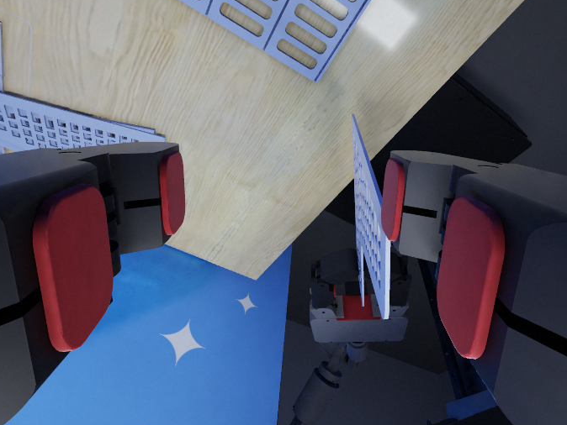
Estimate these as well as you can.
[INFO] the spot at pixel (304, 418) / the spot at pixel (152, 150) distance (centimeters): 85.3
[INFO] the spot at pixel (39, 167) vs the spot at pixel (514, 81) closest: spot at pixel (39, 167)
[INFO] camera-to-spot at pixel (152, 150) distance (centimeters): 13.3
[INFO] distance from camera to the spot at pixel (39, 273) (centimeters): 6.5
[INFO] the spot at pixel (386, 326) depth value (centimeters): 61.8
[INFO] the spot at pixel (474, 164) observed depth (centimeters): 11.0
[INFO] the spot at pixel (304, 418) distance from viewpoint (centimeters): 80.8
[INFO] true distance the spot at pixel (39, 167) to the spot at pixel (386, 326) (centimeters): 63.1
